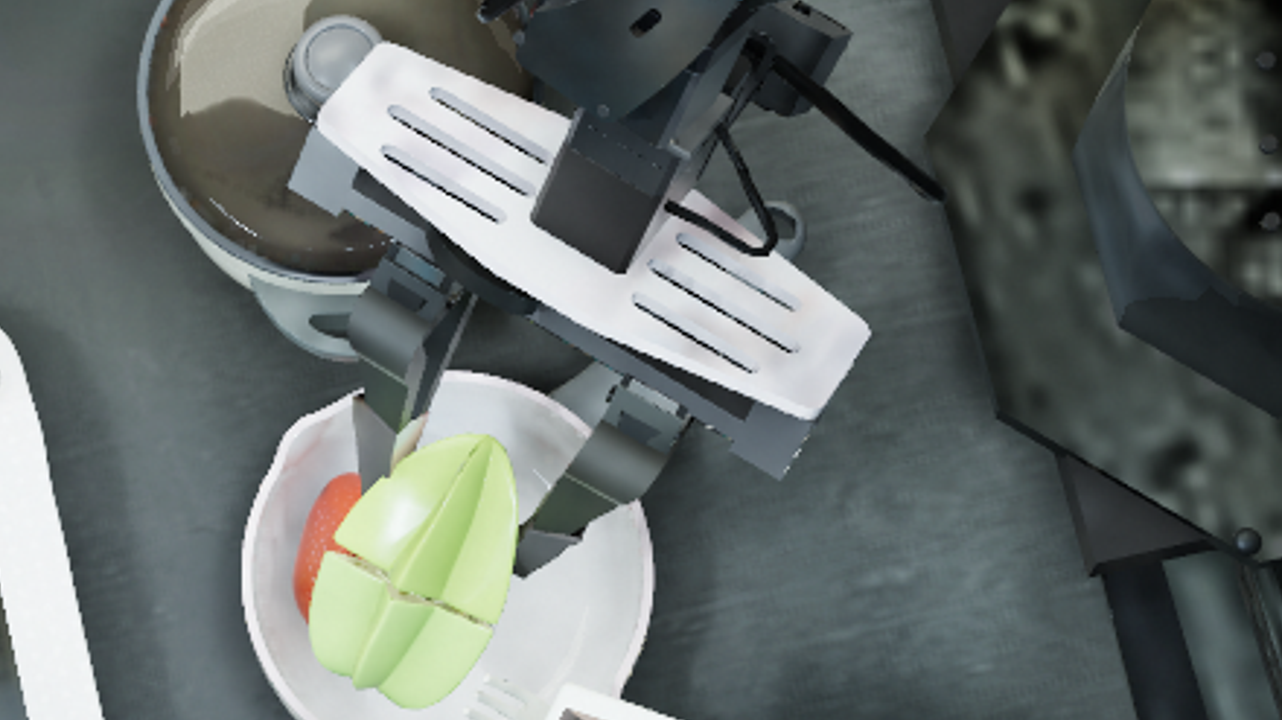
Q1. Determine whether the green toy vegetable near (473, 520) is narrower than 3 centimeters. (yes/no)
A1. no

